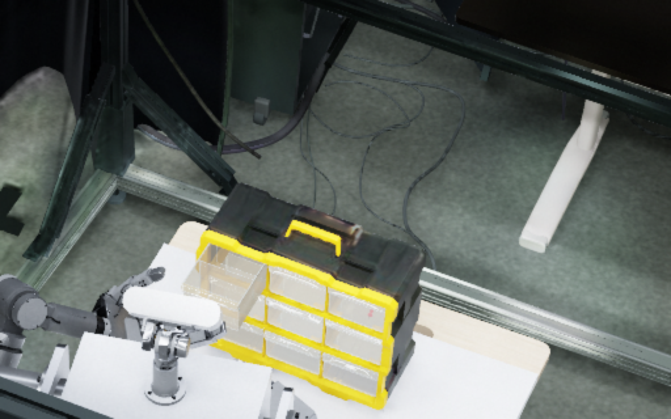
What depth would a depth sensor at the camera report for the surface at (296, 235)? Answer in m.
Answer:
Looking through the camera, the surface at (296, 235) is about 4.44 metres away.
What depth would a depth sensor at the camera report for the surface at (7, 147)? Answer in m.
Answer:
Looking through the camera, the surface at (7, 147) is about 6.05 metres away.
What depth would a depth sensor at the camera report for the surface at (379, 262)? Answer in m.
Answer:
Looking through the camera, the surface at (379, 262) is about 4.41 metres away.
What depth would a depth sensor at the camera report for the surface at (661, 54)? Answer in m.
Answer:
Looking through the camera, the surface at (661, 54) is about 5.31 metres away.
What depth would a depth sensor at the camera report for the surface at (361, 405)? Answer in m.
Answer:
Looking through the camera, the surface at (361, 405) is about 4.58 metres away.
